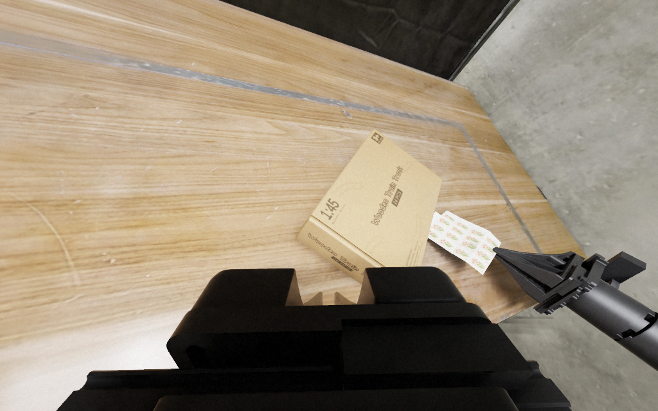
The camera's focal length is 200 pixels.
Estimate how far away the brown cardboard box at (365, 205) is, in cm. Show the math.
True size ≈ 14.2 cm
Edges: (333, 182), (425, 248)
Size in pixels = √((425 - 333)² + (248 - 182)²) = 113 px
Depth = focal length · true size / size in pixels = 200 · 14.2 / 113 = 25.1 cm
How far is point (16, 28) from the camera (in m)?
0.259
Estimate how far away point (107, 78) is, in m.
0.275
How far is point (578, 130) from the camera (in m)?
0.570
